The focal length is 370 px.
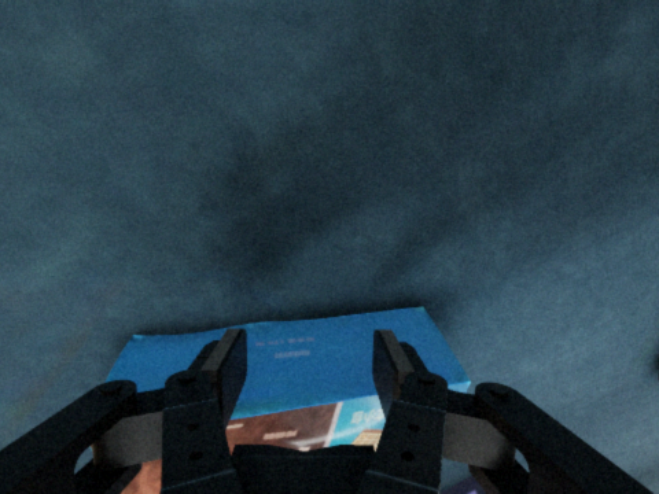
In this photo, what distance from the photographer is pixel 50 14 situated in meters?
0.111

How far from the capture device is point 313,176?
0.511ft

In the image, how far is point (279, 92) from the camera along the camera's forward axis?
5.35 inches

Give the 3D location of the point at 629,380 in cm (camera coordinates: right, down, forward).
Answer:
(23.8, 10.6, 29.9)

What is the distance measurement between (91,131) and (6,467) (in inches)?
4.14

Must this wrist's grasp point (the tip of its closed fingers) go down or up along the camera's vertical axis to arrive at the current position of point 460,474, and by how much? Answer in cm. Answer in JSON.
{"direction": "down", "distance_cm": 15.8}

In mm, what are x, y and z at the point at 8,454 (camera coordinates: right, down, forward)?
(-66, 43, 74)

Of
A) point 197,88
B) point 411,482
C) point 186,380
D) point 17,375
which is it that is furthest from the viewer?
point 17,375

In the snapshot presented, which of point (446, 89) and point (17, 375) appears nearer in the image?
point (446, 89)

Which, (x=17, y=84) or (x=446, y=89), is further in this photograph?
(x=446, y=89)

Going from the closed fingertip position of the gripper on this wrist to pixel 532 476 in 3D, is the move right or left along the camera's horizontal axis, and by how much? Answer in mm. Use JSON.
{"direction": "right", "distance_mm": 53}

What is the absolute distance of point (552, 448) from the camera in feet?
0.266

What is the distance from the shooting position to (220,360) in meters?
0.119

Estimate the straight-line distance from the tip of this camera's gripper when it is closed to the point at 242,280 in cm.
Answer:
5.2

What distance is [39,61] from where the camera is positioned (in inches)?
4.60

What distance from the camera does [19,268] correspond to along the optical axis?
152 mm

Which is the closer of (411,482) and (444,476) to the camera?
(411,482)

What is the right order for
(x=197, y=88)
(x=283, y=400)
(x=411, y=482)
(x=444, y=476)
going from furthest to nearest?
(x=444, y=476) > (x=283, y=400) > (x=197, y=88) > (x=411, y=482)

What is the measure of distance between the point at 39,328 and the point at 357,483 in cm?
17.1

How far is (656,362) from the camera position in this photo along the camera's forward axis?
29.2 cm

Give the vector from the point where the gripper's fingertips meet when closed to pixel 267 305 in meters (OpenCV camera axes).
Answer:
(-0.024, -0.014, 0.039)

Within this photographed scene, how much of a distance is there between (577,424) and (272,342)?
0.298 metres

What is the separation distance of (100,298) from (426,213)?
15.6 centimetres

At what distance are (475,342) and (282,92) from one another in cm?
18.9

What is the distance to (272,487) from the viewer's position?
2.74 inches

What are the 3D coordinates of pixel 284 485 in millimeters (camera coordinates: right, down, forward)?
(-9, 45, 70)
